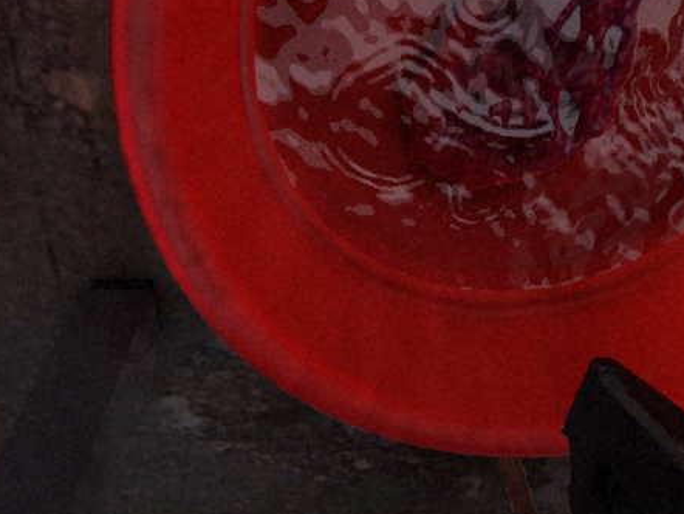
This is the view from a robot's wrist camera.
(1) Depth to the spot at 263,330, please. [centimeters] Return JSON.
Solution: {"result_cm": 37.9}
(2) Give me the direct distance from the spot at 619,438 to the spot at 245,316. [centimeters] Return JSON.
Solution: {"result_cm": 29.9}
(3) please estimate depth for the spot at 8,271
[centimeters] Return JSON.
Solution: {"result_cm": 53.9}
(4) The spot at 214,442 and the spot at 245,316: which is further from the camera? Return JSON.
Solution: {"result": "spot at 214,442"}
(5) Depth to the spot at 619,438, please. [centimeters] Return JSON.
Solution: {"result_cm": 8.4}
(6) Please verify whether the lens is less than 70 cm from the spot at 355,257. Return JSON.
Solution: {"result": true}
